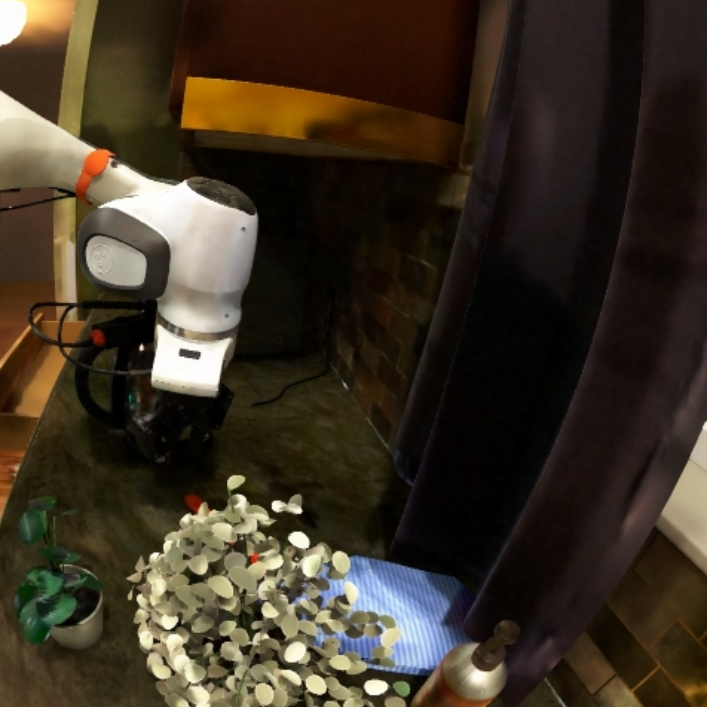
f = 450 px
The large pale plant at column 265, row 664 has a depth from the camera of 27.7 cm.
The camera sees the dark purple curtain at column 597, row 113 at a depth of 32.1 cm.
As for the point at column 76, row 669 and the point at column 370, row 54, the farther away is the point at column 370, row 54.
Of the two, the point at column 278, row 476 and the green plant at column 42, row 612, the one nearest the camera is the green plant at column 42, row 612.
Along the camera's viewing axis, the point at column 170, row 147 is 123.6 cm out.
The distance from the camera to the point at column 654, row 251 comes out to 27.0 cm.
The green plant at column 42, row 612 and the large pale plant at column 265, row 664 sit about 19.9 cm from each other.
